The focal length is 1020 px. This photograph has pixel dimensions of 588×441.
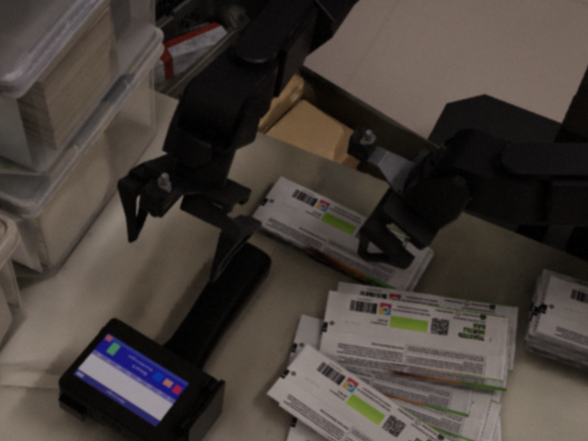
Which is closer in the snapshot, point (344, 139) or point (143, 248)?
point (143, 248)

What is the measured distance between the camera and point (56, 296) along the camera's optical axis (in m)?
1.21

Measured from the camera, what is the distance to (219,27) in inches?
88.04

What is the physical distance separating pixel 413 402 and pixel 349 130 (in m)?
0.70

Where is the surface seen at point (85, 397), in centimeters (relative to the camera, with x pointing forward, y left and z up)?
(105.8, 21.7, -18.5)

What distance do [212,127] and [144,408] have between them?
30.0cm

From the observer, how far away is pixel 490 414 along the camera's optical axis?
1146 mm

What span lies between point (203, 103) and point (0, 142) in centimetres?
23.5

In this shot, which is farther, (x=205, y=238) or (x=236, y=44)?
(x=205, y=238)

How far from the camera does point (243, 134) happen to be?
102.0 centimetres

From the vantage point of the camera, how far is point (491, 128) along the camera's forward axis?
2085 mm

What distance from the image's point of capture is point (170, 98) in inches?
54.68

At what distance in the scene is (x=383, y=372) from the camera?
3.828 feet

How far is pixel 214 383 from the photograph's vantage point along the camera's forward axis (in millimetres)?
1069

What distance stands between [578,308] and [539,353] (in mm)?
67

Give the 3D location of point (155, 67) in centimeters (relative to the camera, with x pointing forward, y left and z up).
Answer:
(216.2, 29.3, 32.5)

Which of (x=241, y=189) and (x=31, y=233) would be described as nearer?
(x=241, y=189)
